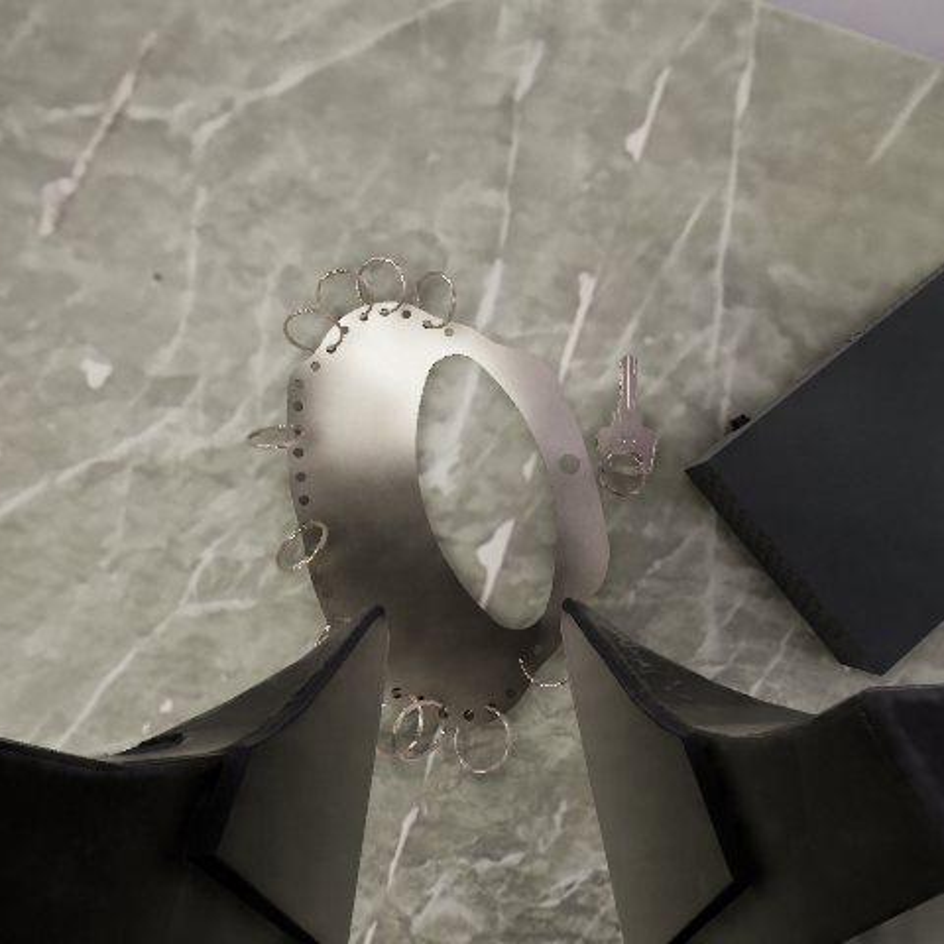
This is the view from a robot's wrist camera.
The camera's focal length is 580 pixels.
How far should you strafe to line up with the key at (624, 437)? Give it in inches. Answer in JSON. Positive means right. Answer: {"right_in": 2.5}
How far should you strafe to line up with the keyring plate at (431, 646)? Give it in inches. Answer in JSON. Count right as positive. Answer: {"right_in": -0.7}
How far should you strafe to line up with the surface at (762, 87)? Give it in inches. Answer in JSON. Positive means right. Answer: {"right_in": 5.5}
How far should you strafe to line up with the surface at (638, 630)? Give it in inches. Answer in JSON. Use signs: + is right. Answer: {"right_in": 2.5}
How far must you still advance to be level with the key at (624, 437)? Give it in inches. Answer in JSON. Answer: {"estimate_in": 3.9}
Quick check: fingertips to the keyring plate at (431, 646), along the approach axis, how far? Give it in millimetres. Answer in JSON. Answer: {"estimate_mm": 37}
